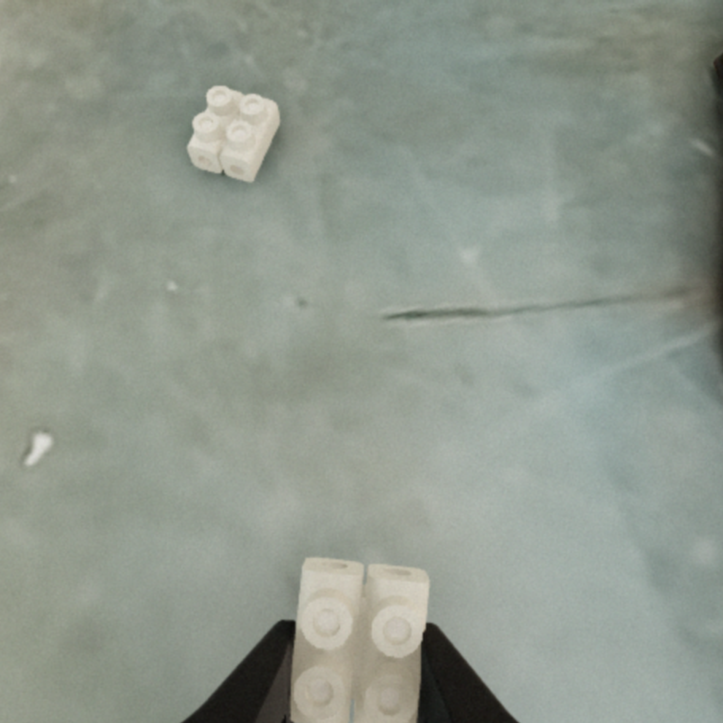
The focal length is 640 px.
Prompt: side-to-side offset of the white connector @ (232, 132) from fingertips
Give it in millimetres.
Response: left: 39 millimetres

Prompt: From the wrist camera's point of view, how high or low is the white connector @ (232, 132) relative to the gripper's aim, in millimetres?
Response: up: 89 millimetres

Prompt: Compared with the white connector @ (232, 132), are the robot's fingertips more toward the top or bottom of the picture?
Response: bottom

